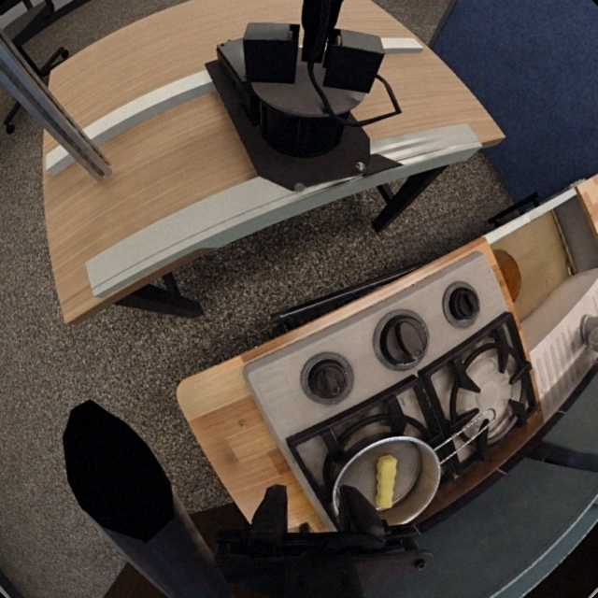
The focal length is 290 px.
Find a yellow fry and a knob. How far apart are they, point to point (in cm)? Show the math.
Yellow fry: pixel (388, 477), depth ≈ 21.0 cm
Knob: pixel (402, 334), depth ≈ 23.8 cm
Offset in the image plane ≈ 12.6 cm
Depth offset = 23.8 - 21.0 = 2.8 cm
Distance = sqrt(offset in the image plane^2 + depth offset^2) = sqrt(12.6^2 + 2.8^2) = 12.9 cm
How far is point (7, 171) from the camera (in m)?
0.787
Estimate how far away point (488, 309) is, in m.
0.270
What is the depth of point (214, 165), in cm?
28.2
